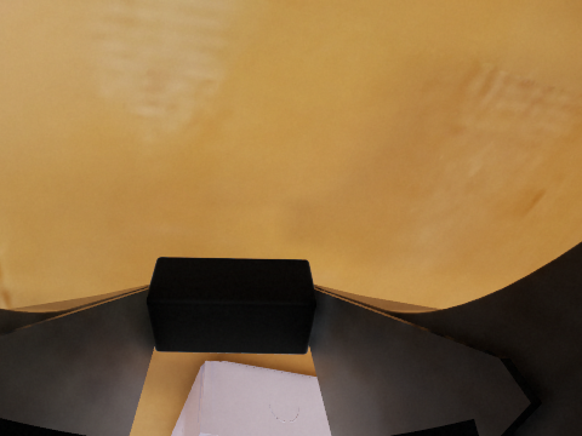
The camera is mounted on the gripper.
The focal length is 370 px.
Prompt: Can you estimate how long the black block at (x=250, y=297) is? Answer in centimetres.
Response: Estimated 4.9 cm.

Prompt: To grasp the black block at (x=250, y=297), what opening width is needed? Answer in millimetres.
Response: About 31 mm.

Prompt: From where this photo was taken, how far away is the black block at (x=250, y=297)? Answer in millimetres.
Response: Around 107 mm.

